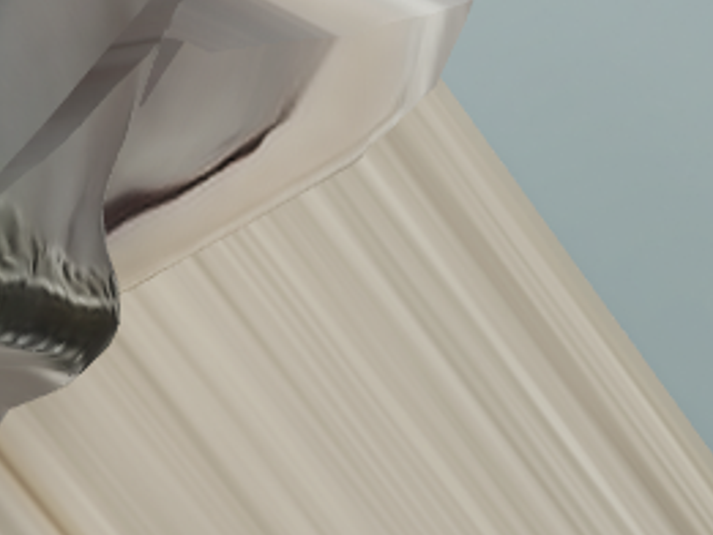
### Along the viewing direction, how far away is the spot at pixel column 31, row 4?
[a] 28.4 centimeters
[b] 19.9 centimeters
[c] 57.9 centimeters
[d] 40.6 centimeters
d

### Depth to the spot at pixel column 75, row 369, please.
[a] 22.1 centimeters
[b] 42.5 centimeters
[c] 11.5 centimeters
b

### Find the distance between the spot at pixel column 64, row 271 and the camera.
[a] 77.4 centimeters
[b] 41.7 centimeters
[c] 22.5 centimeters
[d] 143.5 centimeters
b

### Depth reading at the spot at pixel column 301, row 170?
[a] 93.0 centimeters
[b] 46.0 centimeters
b

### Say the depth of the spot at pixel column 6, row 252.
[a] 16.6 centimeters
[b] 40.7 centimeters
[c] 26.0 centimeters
b

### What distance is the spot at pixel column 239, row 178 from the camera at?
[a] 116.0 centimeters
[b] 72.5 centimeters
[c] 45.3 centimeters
c

